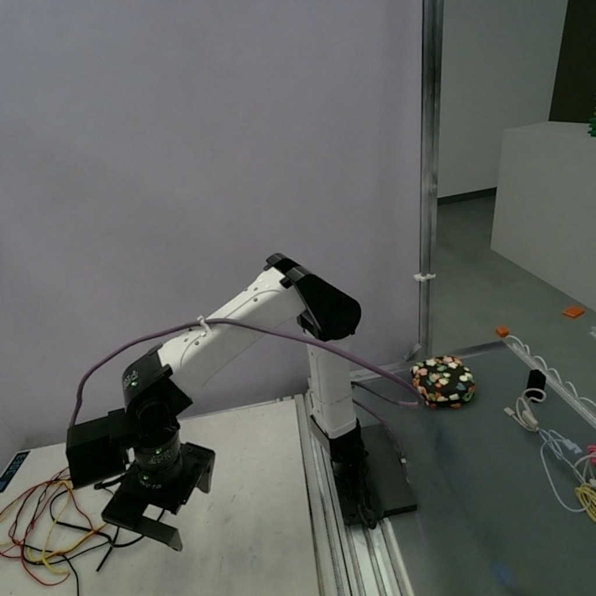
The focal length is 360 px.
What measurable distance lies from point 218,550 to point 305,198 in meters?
0.67

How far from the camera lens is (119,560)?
638 millimetres

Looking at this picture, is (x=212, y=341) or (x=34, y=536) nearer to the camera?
(x=212, y=341)

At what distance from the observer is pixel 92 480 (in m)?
0.42

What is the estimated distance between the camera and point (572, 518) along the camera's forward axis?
1.921 ft

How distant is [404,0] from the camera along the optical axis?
60.9 centimetres

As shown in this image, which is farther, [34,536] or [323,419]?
[34,536]

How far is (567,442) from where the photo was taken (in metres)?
0.62

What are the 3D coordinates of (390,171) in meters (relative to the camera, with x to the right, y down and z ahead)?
(0.189, -0.257, 0.740)

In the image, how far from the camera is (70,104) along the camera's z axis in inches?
24.63

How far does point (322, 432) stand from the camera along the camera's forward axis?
60.4 centimetres

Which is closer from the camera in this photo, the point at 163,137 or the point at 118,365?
the point at 163,137

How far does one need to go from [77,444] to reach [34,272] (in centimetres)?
51.5

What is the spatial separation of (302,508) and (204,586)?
196mm

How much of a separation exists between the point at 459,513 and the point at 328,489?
0.767ft

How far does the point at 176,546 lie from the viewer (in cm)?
49.5

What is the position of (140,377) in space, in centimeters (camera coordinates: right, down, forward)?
(-18.1, 9.1, 41.8)
